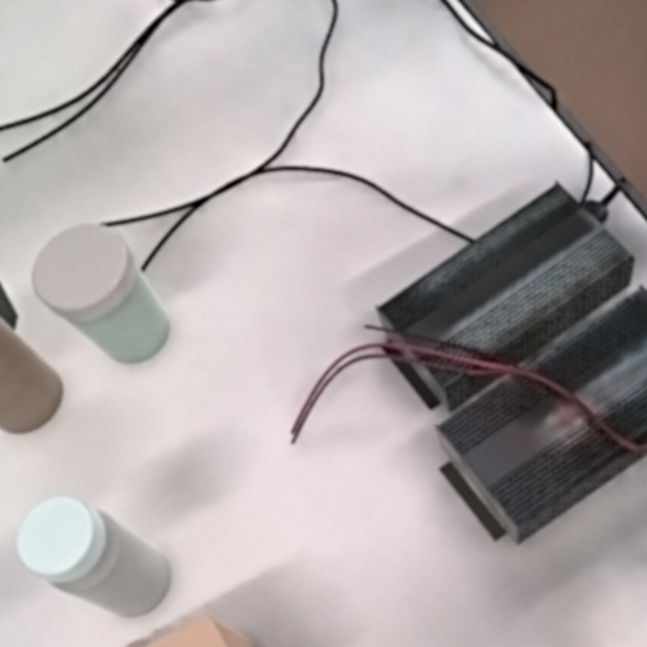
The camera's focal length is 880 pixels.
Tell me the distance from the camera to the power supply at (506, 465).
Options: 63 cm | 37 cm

63 cm

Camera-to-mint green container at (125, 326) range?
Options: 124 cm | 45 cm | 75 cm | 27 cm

75 cm

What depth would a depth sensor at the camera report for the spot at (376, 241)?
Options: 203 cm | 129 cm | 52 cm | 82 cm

82 cm

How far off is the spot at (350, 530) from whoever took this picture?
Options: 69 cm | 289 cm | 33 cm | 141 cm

69 cm

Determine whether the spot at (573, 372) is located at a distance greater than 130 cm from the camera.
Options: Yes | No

No

